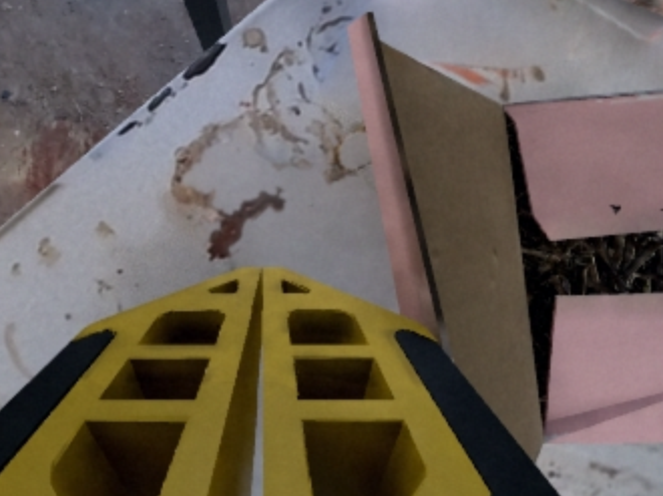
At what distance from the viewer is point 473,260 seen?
11.6 centimetres

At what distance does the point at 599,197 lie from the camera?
0.151 metres

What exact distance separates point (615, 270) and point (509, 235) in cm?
4.9

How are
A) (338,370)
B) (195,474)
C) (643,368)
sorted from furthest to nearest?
(643,368) → (338,370) → (195,474)

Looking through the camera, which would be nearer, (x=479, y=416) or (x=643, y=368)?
(x=479, y=416)

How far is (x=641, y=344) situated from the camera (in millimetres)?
148

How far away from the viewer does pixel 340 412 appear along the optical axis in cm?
4.3

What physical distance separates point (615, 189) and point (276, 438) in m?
0.163

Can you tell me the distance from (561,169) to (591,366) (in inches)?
2.73

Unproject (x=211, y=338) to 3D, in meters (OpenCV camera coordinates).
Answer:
(-0.022, 0.016, 0.066)

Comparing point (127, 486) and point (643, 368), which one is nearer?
point (127, 486)

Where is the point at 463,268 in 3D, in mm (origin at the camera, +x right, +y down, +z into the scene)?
(34, 4, 111)

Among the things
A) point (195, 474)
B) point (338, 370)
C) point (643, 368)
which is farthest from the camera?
point (643, 368)

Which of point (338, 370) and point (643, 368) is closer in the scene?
point (338, 370)

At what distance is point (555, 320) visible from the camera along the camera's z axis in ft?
0.464

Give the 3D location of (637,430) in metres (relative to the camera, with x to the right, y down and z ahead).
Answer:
(0.102, 0.061, 0.154)

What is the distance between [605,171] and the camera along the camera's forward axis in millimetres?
152

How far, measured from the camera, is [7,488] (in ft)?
0.100

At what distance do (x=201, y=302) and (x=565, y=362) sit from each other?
0.133m

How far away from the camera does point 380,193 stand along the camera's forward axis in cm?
8.1

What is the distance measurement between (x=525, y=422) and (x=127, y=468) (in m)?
0.122

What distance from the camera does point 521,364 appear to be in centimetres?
13.3
